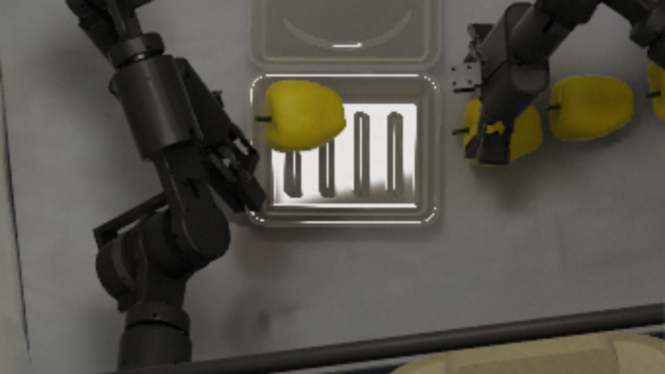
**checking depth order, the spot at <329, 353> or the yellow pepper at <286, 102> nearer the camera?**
the spot at <329, 353>

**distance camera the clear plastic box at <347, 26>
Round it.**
~4.6 metres

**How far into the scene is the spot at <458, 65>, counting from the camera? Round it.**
~4.4 metres

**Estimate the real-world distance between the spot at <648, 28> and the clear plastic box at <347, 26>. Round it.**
~0.5 metres

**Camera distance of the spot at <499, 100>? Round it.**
~4.3 metres

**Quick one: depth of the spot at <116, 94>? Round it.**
~4.4 metres

